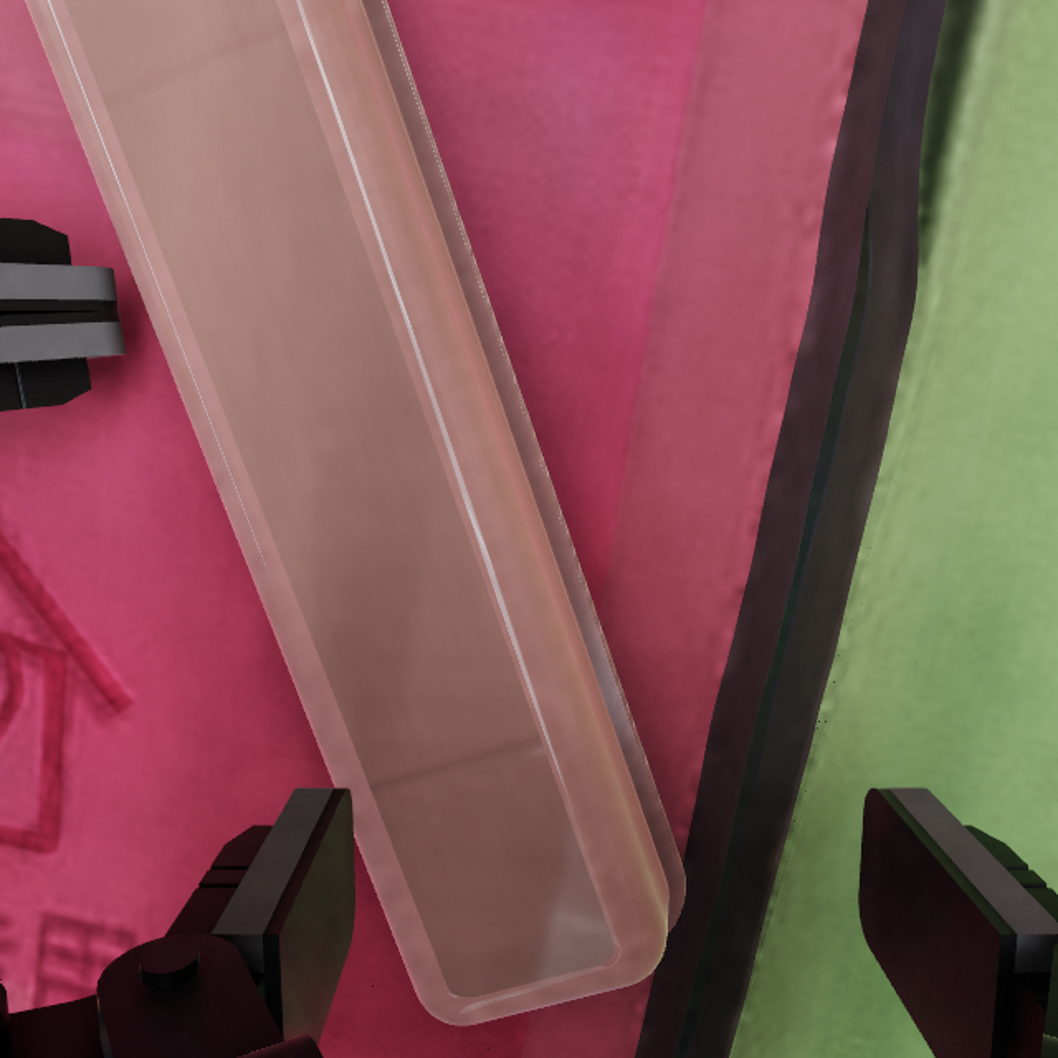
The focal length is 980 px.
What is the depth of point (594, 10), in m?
0.15
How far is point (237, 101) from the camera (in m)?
0.13
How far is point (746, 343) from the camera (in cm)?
15.9
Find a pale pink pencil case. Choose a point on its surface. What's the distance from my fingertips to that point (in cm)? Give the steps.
Where the fingertips would meet: pixel (607, 852), depth ≈ 13.3 cm
Pale pink pencil case: pixel (528, 824), depth ≈ 14.8 cm
Ahead = object depth - fingertip depth = 14.8 - 13.3 = 1.5 cm
Right of the fingertips ≈ -1.1 cm
Down from the fingertips ≈ 0.1 cm
Distance = √(ahead² + right² + down²) = √(1.5² + (-1.1)² + 0.1²) = 1.9 cm
